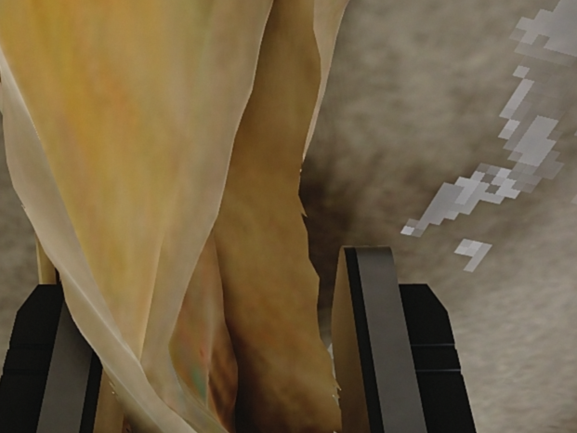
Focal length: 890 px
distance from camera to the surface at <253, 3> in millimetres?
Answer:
68 millimeters.
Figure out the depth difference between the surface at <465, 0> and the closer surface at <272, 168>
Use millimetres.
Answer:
47 millimeters.
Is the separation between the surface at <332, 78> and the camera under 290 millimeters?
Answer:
Yes.
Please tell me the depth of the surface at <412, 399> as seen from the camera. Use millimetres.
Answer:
108 millimeters.
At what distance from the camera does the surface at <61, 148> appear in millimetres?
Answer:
58 millimeters.
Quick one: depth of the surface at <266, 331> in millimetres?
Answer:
109 millimeters.
